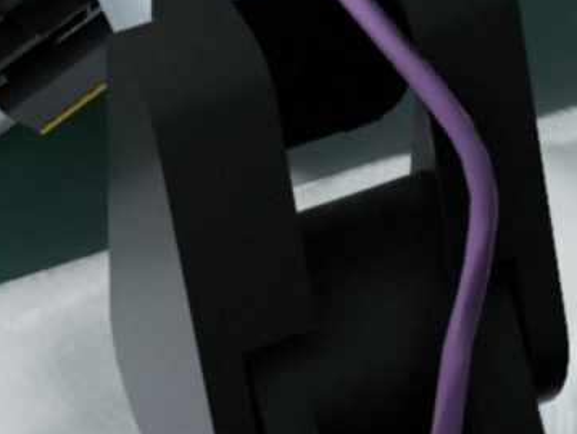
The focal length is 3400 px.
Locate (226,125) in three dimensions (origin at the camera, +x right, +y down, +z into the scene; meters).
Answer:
(-0.013, -0.020, 0.739)

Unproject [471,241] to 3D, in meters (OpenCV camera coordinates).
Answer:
(0.041, 0.005, 0.762)

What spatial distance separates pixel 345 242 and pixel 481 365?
0.042 metres

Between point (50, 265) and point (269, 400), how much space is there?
0.379 metres

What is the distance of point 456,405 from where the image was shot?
2.535 ft

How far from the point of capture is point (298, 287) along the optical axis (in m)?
0.759

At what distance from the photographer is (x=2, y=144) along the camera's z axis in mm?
1160

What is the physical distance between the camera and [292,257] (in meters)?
0.756

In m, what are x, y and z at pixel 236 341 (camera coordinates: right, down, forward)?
(-0.012, 0.028, 0.757)

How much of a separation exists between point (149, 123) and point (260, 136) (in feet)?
0.085

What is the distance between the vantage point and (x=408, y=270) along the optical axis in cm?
78.1

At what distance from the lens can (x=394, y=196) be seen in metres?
0.797

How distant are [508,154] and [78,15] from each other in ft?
1.017

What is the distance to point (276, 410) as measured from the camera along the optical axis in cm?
76.8

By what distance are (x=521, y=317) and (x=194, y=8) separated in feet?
0.360

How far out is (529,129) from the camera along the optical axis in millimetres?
772

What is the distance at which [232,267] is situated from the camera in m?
0.751

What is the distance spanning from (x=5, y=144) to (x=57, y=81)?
0.101 m
